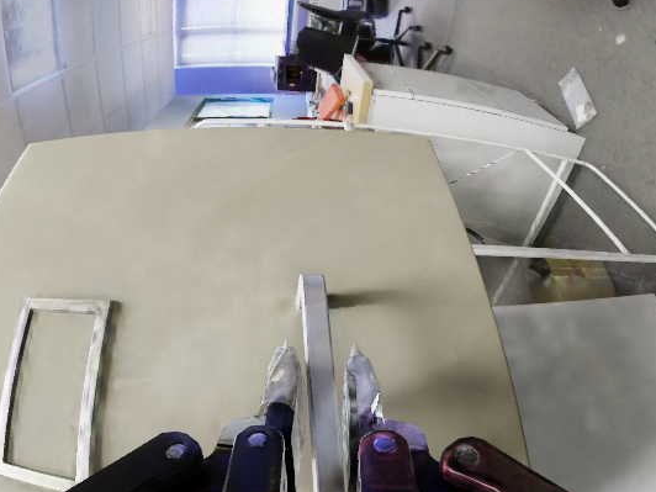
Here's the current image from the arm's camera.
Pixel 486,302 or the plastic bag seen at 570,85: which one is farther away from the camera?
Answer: The plastic bag seen at 570,85.
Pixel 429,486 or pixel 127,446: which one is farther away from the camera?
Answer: Pixel 127,446.
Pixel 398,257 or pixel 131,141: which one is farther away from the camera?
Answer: Pixel 131,141.
